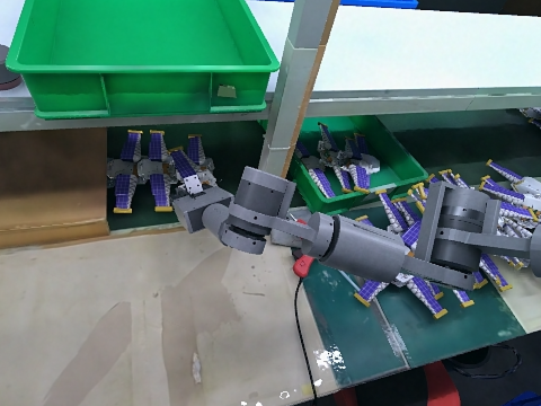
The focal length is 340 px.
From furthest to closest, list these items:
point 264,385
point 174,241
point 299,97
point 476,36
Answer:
point 476,36 → point 174,241 → point 264,385 → point 299,97

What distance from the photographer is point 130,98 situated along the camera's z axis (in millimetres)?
498

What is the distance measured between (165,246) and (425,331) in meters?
0.621

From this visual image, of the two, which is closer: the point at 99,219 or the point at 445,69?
the point at 99,219

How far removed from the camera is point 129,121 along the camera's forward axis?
0.584m

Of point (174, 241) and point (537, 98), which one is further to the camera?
point (537, 98)

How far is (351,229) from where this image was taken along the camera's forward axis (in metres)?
0.446

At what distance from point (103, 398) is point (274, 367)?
1.017 ft

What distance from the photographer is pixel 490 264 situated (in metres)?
0.902

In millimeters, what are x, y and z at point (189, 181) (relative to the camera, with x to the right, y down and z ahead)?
(-151, -41, 639)

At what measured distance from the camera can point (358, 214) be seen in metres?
0.970

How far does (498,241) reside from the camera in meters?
0.446

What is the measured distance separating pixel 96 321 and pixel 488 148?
1.389m

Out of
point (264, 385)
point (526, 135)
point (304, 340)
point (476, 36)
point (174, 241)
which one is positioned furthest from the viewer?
point (526, 135)

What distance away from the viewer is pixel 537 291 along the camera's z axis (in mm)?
912

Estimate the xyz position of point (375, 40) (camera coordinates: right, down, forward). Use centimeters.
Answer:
(25.8, -40.1, 85.1)

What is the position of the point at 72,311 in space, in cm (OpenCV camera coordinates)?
(-39.1, 21.5, 67.2)

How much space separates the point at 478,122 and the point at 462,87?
76.9cm

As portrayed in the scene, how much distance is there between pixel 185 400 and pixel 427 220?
51.2cm

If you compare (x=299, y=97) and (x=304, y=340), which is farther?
(x=304, y=340)

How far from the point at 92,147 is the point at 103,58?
13.39 inches

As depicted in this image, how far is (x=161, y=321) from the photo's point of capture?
69.1 centimetres

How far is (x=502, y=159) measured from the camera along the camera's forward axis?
50.29 inches
